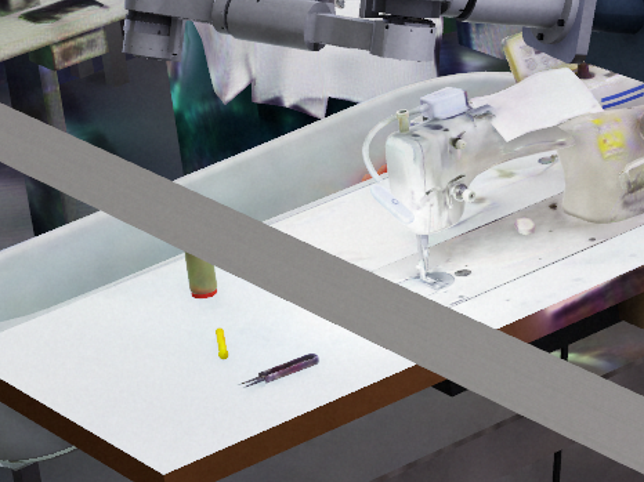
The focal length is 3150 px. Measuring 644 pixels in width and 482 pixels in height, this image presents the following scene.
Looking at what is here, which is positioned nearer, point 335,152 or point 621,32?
point 621,32

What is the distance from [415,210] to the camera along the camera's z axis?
14.064 feet

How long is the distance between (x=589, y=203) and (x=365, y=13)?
912 millimetres

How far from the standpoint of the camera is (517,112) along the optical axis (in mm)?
4321

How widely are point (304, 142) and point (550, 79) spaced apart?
0.726 meters

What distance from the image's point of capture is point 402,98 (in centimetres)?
510.8

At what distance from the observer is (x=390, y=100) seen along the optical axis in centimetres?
509.8

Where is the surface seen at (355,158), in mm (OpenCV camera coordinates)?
(54, -133, 5061)

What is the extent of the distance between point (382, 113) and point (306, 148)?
0.153 m

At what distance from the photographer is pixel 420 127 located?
4295 millimetres

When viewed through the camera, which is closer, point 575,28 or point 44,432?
point 575,28

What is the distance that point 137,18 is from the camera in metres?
3.812

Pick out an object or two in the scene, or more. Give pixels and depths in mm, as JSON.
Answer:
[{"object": "dark thread snips", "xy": [301, 362], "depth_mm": 4170}, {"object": "white paper sheet", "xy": [543, 104], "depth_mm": 4336}]

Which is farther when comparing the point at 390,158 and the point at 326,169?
the point at 326,169

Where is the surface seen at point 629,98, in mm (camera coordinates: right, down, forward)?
(430, -199, 4431)

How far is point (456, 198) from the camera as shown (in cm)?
427.6

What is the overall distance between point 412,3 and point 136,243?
4.416ft

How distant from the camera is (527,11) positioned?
366.1 centimetres
